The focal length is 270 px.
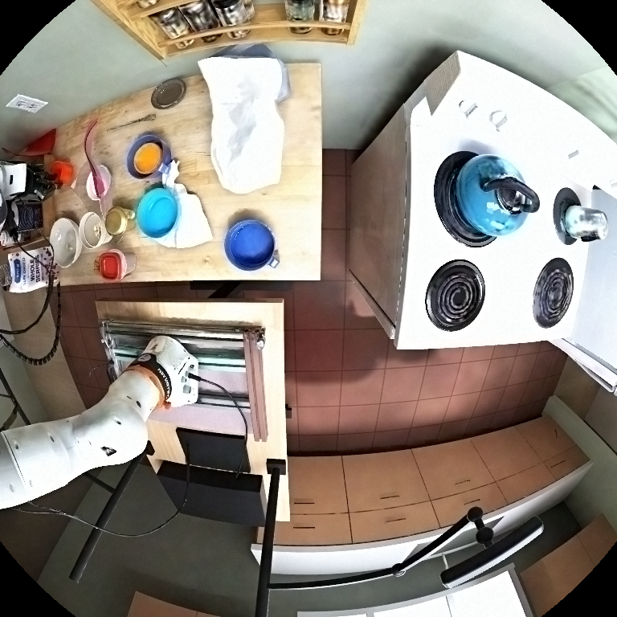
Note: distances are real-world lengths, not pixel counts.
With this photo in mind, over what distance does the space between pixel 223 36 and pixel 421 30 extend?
374 mm

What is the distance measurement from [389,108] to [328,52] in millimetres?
396

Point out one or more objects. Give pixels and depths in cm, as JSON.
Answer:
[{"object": "small dark grey dish", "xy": [168, 91], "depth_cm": 43.5}, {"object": "white bag", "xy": [240, 121], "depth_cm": 39.5}, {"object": "pink plastic bag", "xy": [79, 185], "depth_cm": 49.9}, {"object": "red lid", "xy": [110, 259], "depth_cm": 49.5}, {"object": "blue cup", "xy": [248, 243], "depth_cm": 57.0}, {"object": "blue kettle", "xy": [483, 212], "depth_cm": 45.2}]

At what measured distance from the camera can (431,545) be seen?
0.331 meters

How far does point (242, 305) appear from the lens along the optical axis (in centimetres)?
67.6

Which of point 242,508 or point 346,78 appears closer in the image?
point 346,78

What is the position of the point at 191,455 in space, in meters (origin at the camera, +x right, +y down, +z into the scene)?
(-0.450, 0.567, 0.848)

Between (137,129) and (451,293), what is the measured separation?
2.978 ft

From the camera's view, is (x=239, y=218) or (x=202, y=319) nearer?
(x=239, y=218)

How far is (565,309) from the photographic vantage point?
62.2 cm

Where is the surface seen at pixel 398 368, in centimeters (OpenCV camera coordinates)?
(60.9, 40.7, 171.1)

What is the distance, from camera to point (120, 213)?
1.567ft

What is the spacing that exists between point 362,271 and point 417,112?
716 mm

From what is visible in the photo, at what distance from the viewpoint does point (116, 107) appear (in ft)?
1.440

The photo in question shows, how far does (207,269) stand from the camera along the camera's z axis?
1.944 ft

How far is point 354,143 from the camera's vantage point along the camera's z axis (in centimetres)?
116.3

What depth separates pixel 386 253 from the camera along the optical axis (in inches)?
29.59

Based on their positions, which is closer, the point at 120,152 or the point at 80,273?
the point at 120,152
